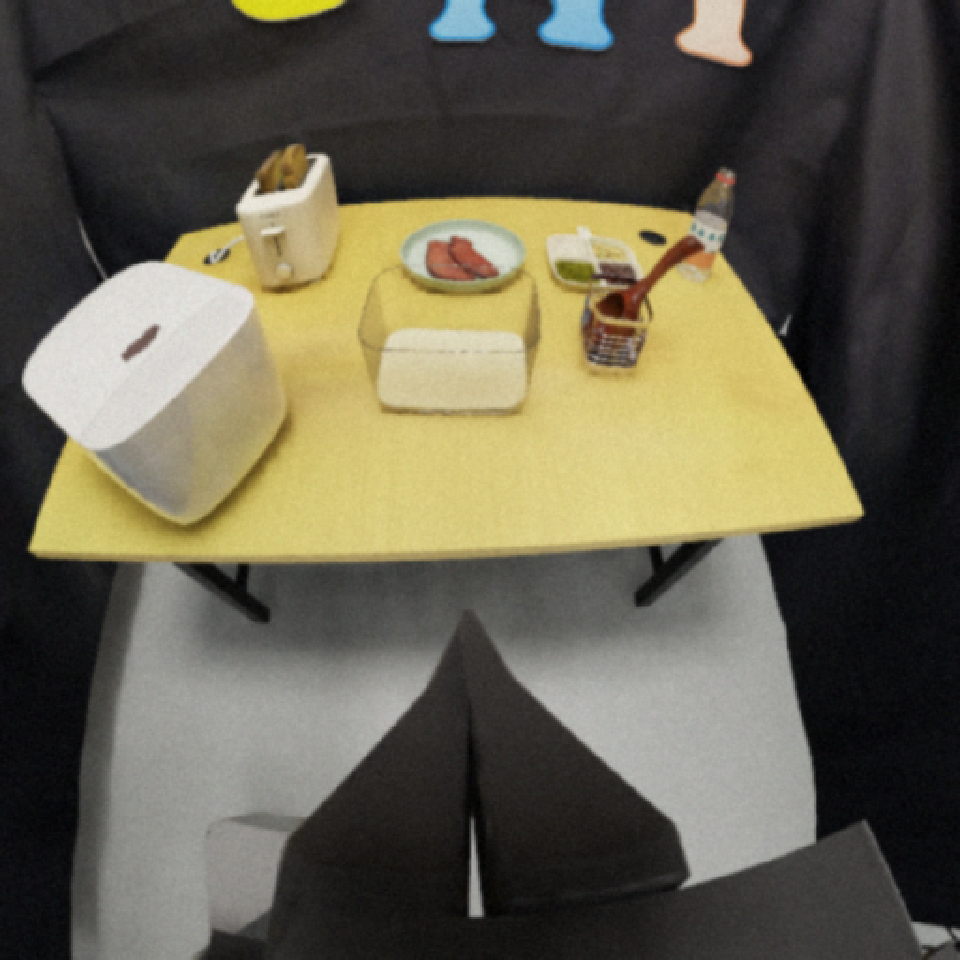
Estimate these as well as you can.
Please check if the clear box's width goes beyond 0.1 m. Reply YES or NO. YES
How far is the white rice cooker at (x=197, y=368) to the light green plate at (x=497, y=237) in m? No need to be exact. Close to 0.60 m.
